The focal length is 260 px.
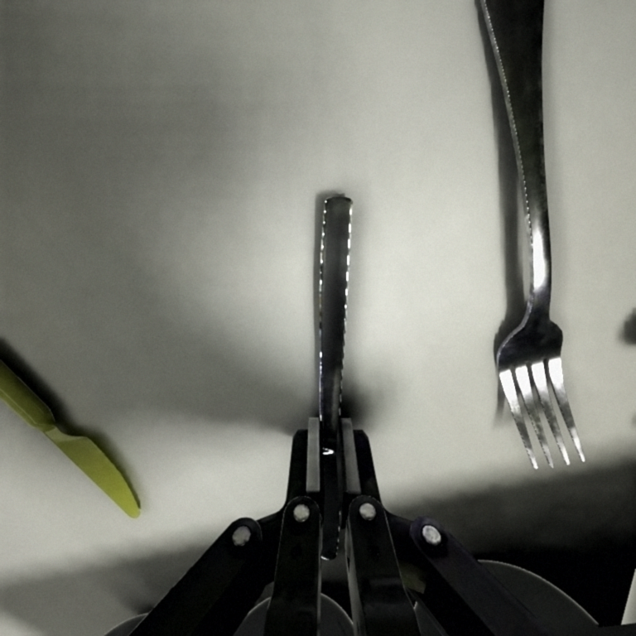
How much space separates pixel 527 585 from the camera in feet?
0.49

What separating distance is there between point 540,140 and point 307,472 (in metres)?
0.13

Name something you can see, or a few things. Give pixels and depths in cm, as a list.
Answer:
- yellow knife [92, 463]: 13.8 cm
- silver fork [509, 31]: 7.0 cm

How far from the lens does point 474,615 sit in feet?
0.21

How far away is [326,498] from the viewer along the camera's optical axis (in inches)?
5.74

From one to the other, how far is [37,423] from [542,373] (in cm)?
23.2

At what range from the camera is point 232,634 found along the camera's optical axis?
0.08 meters

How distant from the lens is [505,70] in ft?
0.24

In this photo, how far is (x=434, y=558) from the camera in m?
0.07

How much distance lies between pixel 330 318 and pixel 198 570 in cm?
8.3

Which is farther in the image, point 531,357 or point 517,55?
point 531,357

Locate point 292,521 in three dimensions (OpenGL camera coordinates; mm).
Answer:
(-8, -63, -82)

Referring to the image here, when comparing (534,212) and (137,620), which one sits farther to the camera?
(137,620)

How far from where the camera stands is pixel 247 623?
0.18 metres

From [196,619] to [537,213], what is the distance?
5.70 inches

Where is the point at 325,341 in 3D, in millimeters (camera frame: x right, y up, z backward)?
(3, -9, -105)

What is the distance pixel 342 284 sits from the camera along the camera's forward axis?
0.313ft

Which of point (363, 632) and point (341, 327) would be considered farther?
point (341, 327)
